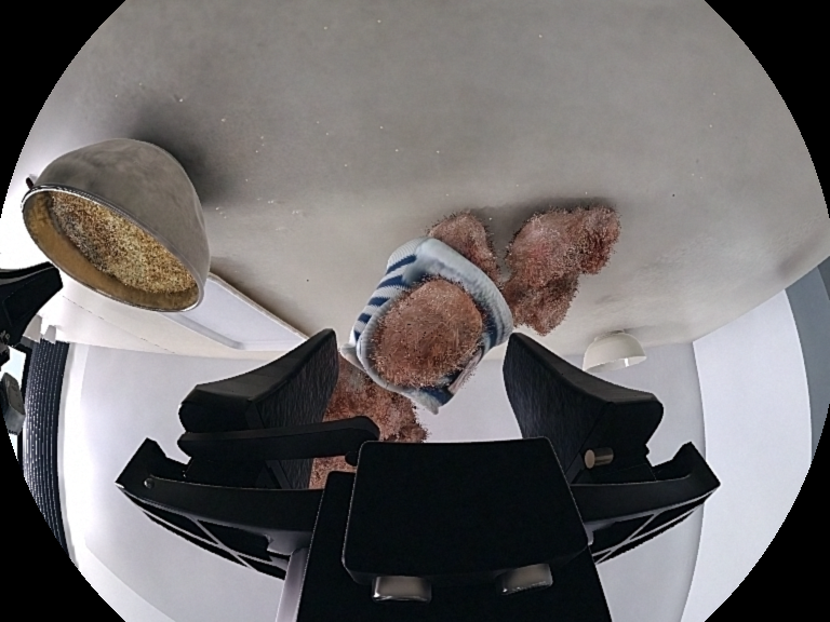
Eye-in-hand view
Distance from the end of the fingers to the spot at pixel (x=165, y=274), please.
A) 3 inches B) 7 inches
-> B
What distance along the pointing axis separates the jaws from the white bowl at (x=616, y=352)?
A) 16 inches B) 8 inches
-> B
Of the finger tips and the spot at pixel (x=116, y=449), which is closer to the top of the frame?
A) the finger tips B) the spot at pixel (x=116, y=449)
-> A
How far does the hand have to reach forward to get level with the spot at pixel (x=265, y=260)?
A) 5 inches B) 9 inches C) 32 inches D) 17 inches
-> A
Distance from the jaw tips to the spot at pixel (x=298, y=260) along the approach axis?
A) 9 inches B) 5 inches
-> B
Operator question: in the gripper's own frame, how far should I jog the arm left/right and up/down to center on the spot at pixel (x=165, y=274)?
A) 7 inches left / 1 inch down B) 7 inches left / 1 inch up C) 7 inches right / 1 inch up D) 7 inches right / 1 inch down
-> B
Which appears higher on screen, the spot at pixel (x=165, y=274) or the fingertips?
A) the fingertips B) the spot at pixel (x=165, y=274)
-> B
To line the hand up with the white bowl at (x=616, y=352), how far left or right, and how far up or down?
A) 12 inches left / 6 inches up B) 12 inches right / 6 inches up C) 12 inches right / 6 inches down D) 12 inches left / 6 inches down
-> C
